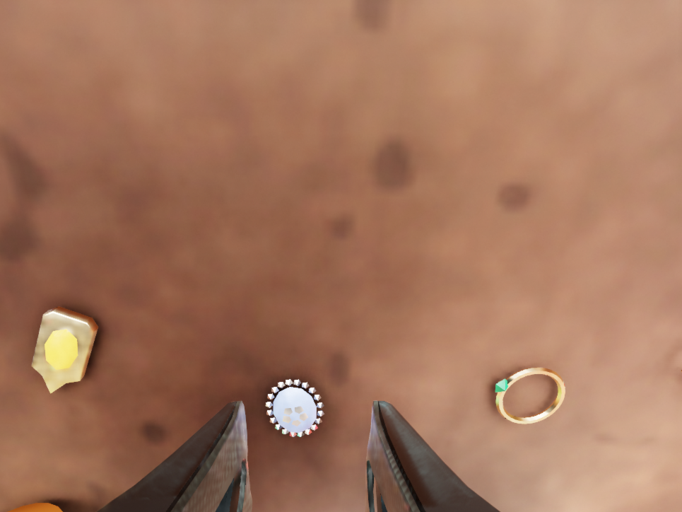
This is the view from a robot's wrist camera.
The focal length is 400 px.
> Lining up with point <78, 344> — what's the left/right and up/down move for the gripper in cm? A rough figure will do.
left 6 centimetres, then up 1 centimetre
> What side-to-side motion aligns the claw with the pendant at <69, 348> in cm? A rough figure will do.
left 6 centimetres
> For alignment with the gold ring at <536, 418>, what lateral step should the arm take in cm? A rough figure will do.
right 6 centimetres
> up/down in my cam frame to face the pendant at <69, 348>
up
